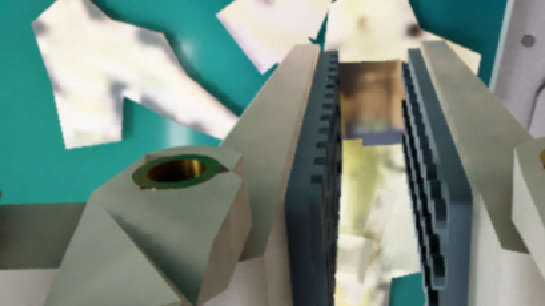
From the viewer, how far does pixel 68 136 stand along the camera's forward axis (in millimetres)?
133

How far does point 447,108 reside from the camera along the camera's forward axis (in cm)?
7.1

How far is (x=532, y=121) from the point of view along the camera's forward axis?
562 millimetres

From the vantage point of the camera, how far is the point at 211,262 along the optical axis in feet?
0.12

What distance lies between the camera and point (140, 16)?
0.12 metres

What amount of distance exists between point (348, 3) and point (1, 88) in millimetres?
68

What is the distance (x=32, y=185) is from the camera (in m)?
0.14

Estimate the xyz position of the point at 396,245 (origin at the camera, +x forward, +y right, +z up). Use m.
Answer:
(0.133, 0.026, -0.019)

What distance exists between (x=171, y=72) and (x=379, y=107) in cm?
4.2

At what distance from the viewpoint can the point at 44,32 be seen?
4.93 inches

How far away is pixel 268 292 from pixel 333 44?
0.08m

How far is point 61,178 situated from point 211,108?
36mm

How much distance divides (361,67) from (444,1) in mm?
24

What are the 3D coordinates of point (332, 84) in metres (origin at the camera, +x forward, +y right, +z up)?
(0.086, 0.008, 0.009)

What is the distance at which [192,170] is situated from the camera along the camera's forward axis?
4.8cm

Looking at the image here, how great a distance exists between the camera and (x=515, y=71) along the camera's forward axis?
0.56 m

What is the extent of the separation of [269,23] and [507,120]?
62 millimetres

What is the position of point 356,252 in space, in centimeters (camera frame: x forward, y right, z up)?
(13.2, 1.7, -2.0)
